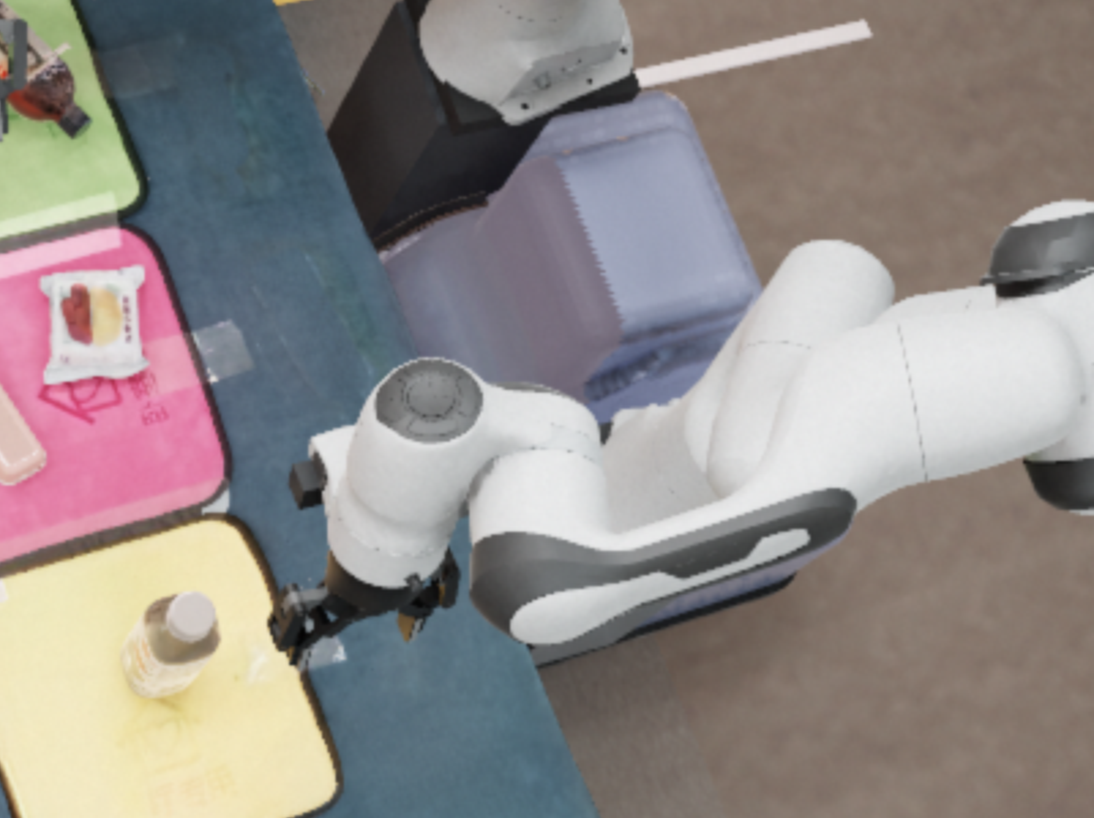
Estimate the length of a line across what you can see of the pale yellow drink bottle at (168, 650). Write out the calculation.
Actual span ≈ 6.7 cm
Edges: (133, 627), (199, 671)
Apparent span = √((199 - 133)² + (671 - 627)²) = 79 px
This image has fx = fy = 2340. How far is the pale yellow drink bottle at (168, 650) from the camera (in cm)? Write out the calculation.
Distance from the camera = focal length · actual span / apparent span = 2340 · 6.7 / 79 = 198.5 cm
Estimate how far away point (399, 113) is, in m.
2.426
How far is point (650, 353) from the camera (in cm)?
236.9
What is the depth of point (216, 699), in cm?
208.6
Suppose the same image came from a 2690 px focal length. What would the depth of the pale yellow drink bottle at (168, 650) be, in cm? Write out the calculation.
Distance from the camera = focal length · actual span / apparent span = 2690 · 6.7 / 79 = 228.1 cm
